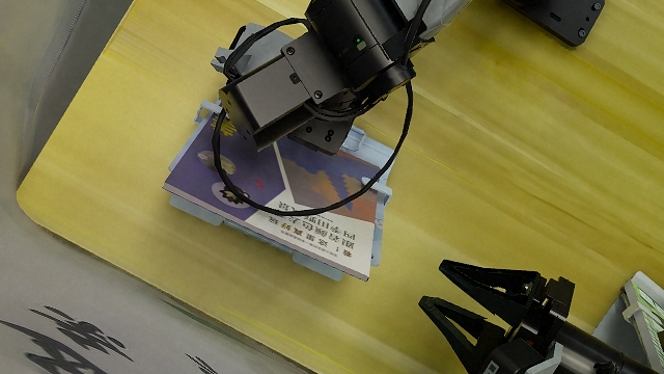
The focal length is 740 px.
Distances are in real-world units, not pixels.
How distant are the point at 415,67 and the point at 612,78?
0.244 meters

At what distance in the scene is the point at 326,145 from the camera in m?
0.668

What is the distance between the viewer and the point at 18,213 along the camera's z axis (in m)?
0.711

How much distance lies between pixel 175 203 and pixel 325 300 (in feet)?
0.638

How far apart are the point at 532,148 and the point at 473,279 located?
32.1cm

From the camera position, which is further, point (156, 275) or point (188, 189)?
point (156, 275)

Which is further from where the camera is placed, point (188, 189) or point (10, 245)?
point (188, 189)

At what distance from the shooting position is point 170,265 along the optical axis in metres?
0.795

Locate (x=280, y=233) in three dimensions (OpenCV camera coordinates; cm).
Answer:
(-4.3, 3.9, 62.5)

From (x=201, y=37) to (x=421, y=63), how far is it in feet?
0.824

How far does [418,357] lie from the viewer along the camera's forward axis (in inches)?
32.59

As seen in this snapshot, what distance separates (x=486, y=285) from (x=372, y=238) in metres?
0.119

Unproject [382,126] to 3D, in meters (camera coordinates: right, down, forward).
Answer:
(0.057, -0.069, 0.843)

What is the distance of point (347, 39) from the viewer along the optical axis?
1.654 feet

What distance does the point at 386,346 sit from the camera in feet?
2.701

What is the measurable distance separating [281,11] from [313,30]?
11.70 inches

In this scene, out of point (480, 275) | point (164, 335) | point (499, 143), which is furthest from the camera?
point (499, 143)

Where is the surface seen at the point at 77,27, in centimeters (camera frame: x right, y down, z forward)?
(-30.5, -19.0, 88.7)

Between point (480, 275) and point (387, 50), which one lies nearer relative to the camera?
point (387, 50)

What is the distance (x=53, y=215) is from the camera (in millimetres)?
781

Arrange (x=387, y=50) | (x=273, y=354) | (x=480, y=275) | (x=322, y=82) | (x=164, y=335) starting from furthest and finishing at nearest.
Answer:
(x=273, y=354) → (x=480, y=275) → (x=322, y=82) → (x=387, y=50) → (x=164, y=335)

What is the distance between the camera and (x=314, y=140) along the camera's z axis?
668 mm

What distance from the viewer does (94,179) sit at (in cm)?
79.1
